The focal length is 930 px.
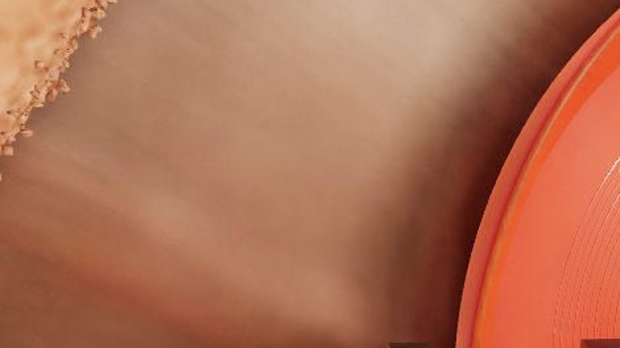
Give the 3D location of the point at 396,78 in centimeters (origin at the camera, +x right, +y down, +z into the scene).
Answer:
(1.6, -1.8, 17.7)

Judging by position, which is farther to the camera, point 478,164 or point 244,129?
point 478,164

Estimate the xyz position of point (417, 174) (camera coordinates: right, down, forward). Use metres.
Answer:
(0.021, 0.000, 0.182)

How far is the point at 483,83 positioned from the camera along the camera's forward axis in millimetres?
185

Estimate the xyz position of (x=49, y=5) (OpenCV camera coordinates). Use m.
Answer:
(-0.033, -0.021, 0.116)

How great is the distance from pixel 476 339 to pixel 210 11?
74 millimetres

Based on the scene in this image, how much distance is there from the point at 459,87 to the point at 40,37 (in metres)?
0.092

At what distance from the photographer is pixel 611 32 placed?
0.168 meters

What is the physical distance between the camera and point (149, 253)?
16.1 cm

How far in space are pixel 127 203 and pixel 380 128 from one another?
0.165 feet

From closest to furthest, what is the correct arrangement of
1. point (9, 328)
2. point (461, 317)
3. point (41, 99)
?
point (41, 99)
point (9, 328)
point (461, 317)

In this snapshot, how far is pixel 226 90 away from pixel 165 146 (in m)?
0.015

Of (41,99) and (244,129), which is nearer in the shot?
(41,99)

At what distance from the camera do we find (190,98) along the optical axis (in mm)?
160

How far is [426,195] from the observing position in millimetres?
184

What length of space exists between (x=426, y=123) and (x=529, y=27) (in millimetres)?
30

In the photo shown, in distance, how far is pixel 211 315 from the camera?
6.61 inches

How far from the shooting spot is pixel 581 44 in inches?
7.65

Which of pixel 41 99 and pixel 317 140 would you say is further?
pixel 317 140

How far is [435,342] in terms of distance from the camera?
19.0 cm

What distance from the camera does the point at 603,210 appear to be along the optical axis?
0.654ft

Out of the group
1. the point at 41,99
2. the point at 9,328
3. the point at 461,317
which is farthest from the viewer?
the point at 461,317

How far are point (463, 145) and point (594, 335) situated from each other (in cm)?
5.4
